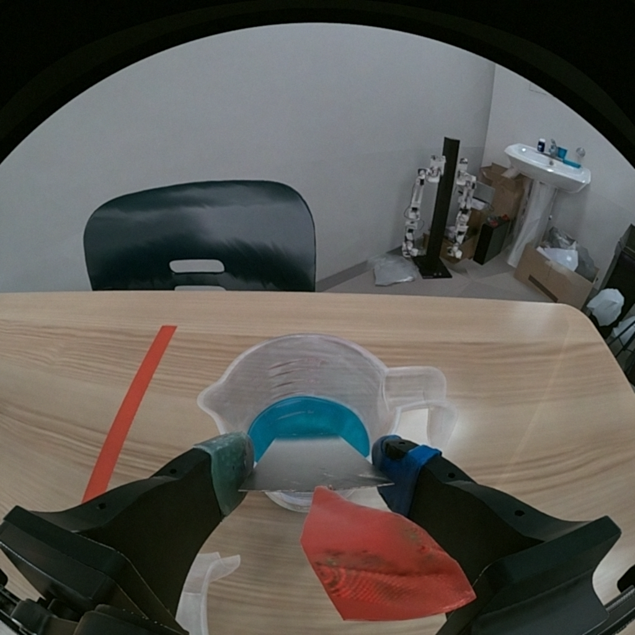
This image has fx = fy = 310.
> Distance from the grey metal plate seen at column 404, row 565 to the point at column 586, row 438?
30.2cm
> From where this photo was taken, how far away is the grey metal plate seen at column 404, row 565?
3.1cm
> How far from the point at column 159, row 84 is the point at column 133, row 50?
100.9cm
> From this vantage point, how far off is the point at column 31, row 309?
34.7cm
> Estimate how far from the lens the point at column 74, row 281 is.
79.8cm
